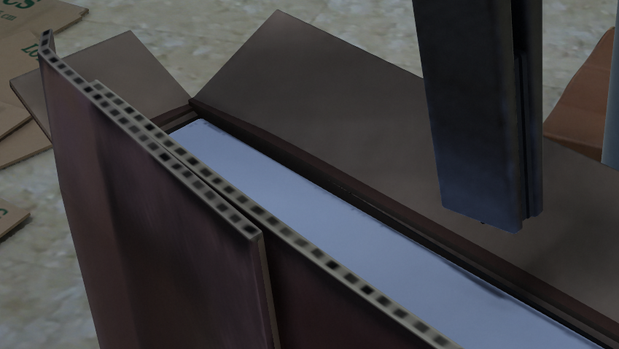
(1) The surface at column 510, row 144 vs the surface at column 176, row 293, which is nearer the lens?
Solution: the surface at column 510, row 144
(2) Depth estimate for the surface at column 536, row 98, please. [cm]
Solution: 27.4cm
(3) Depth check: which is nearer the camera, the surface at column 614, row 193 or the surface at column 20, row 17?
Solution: the surface at column 614, row 193
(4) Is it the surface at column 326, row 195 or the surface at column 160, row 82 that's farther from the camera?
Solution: the surface at column 160, row 82
